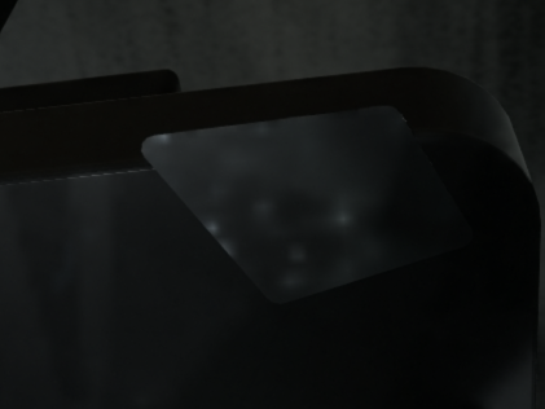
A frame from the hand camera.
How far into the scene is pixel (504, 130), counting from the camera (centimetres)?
12.5 cm
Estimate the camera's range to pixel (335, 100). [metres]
0.126 m
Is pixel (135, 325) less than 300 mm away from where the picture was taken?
yes
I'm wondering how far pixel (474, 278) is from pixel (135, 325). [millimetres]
46 mm
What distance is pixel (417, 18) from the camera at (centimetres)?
108.3 cm
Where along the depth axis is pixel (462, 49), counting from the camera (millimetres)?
1105 mm
